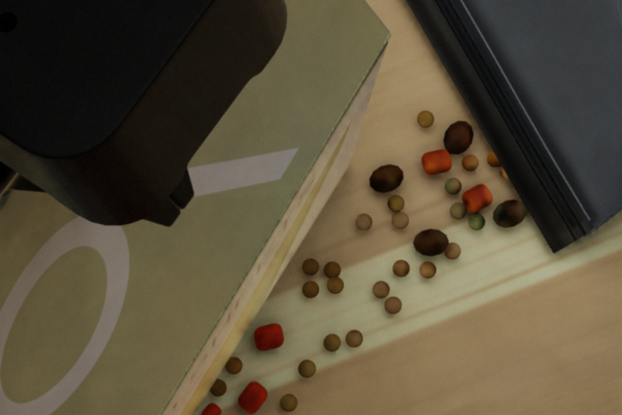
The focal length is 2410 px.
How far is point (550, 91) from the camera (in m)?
0.75
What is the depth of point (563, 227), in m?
0.74
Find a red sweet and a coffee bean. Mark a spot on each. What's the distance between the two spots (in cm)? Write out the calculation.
Red sweet: pixel (266, 337), depth ~ 72.7 cm
Coffee bean: pixel (426, 241), depth ~ 73.5 cm
Difference across the image ~ 5.7 cm
Depth difference = 73.5 - 72.7 = 0.8 cm
Total distance = sqrt(difference across the image**2 + depth difference**2) = sqrt(5.7**2 + 0.8**2) = 5.8 cm
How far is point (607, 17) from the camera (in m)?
0.74
